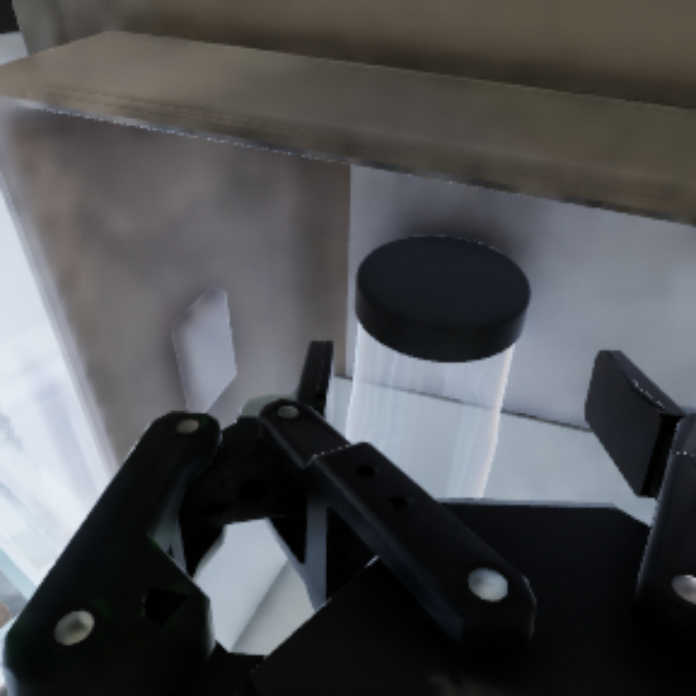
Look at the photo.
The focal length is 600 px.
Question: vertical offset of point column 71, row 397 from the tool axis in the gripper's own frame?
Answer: Down by 7.8 centimeters

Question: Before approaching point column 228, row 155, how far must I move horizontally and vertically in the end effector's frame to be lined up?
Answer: Left by 6.3 centimeters / up by 5.7 centimeters

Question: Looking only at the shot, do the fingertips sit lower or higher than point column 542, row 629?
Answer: Higher

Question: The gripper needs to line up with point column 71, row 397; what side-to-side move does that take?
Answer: Left by 18.4 centimeters

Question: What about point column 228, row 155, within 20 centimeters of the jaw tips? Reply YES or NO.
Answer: YES

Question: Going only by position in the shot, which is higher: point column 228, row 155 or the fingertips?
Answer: Point column 228, row 155

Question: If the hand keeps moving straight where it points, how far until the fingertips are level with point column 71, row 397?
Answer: Roughly 12.7 centimeters

